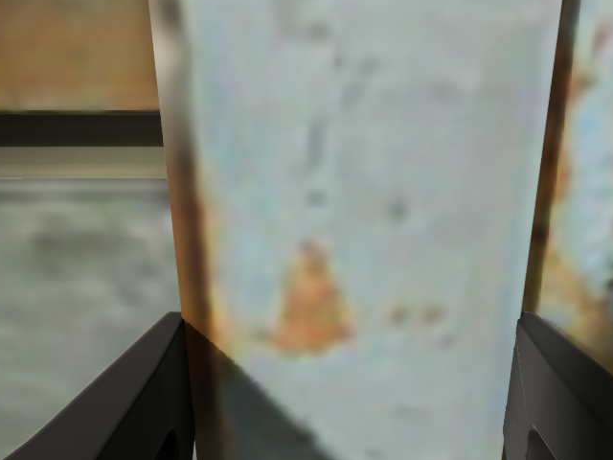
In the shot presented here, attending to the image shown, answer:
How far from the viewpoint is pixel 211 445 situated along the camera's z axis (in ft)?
0.320

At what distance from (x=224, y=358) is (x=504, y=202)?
0.040 metres

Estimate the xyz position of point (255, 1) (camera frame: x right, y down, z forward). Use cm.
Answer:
(-0.5, -2.3, 7.3)

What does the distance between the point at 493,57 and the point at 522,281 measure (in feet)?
0.090

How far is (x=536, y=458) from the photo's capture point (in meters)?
0.084

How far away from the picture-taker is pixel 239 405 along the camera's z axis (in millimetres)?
95

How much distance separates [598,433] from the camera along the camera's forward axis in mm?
63

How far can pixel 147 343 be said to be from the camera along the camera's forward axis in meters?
0.081

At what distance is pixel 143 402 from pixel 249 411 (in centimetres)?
2.7

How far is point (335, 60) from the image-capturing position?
7.5 centimetres

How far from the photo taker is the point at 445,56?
2.93 inches

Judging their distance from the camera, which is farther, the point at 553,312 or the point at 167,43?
the point at 553,312

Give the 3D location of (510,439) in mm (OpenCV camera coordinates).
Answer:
(26, 27, 91)

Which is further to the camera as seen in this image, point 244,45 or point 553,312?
point 553,312

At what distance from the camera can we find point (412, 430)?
0.096 metres

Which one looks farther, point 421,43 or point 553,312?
point 553,312

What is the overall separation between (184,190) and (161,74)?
0.013 m

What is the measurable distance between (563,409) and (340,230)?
31 mm

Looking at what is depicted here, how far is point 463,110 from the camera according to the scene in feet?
0.252

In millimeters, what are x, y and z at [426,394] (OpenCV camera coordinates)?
(16, 22, 93)
